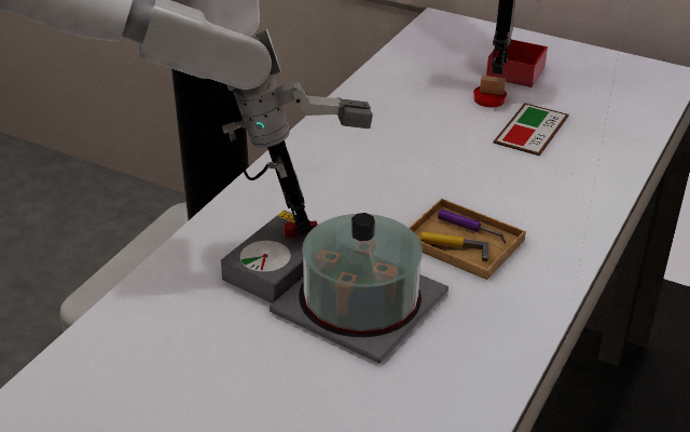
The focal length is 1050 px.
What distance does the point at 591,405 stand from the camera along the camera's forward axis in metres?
2.34

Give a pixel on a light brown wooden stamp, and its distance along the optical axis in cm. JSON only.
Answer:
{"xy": [488, 86], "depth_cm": 193.6}

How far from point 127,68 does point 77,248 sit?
50.6 centimetres

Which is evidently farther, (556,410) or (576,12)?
(556,410)

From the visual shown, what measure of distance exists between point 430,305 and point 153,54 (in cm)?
50.6

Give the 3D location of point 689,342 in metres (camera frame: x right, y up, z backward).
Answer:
(0.827, -0.304, -2.511)

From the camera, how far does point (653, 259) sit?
7.732 ft

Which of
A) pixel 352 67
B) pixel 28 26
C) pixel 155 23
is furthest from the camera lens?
pixel 28 26

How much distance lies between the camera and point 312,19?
2464 mm

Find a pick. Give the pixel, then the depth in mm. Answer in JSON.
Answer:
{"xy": [458, 220], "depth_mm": 1610}

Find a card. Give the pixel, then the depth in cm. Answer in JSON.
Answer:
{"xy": [530, 131], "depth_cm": 185.6}

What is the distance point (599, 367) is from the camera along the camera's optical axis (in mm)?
2438

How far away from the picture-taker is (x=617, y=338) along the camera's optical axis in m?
2.40

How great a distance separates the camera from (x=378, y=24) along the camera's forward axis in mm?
2381

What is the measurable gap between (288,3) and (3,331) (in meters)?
1.04

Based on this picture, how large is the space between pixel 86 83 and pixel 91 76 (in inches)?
1.39

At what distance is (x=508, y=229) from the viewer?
160.5cm

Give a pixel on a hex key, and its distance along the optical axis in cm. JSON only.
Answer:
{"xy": [436, 238], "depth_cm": 156.7}

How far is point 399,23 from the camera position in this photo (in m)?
2.35

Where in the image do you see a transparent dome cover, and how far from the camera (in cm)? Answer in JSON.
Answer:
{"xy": [362, 286], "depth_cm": 135.5}

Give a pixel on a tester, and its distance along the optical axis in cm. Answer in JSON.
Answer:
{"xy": [273, 277], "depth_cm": 145.8}

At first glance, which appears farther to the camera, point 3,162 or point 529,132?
point 3,162

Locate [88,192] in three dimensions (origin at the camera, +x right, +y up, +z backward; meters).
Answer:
(-0.732, 0.066, -2.990)
